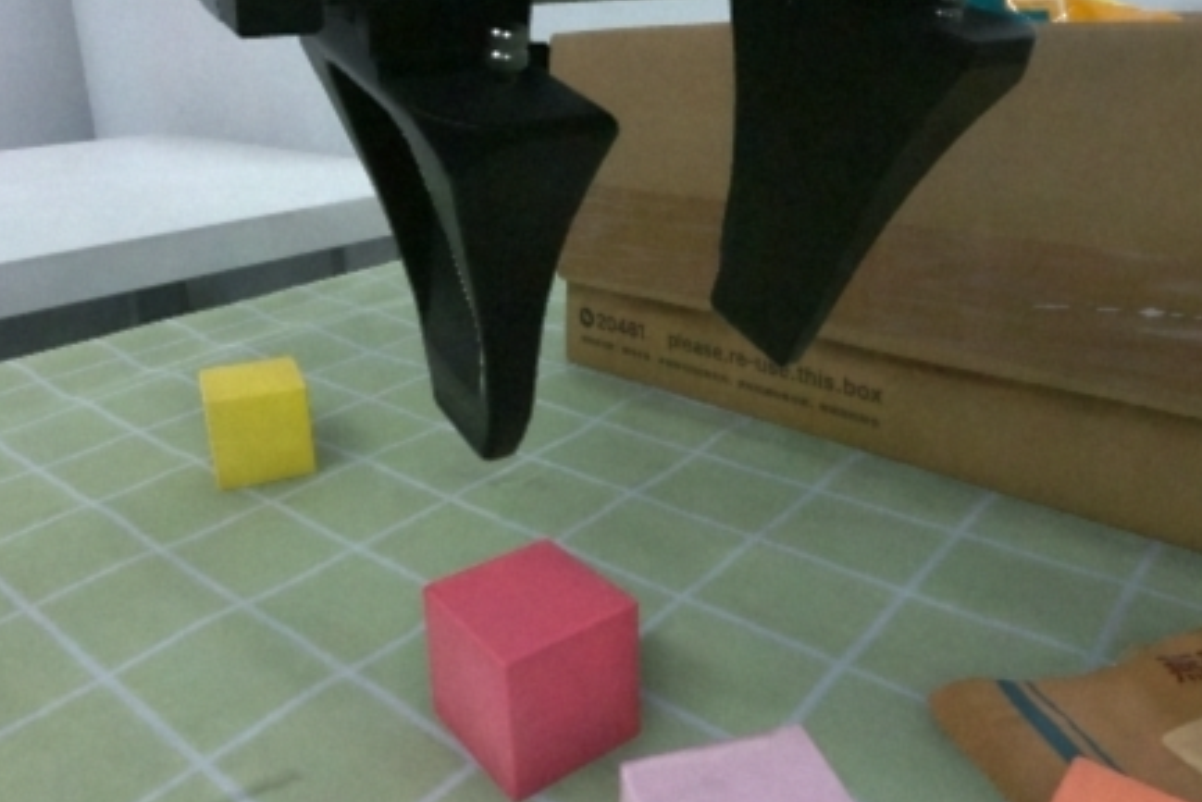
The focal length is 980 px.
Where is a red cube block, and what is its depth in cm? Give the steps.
Pixel: (548, 689)
Endpoints: (497, 558), (579, 768)
Apparent span = √((579 − 497)² + (768 − 558)²) = 225 px
Real span ≈ 4.8 cm
Depth = focal length × real span ÷ apparent span = 980 × 4.8 ÷ 225 = 20.9 cm
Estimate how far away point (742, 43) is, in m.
0.19
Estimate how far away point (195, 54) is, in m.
1.11
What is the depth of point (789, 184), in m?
0.18
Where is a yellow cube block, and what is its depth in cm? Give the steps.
Pixel: (278, 425)
Endpoints: (250, 363), (269, 482)
Apparent span = √((269 − 250)² + (482 − 363)²) = 121 px
Real span ≈ 4.5 cm
Depth = focal length × real span ÷ apparent span = 980 × 4.5 ÷ 121 = 36.4 cm
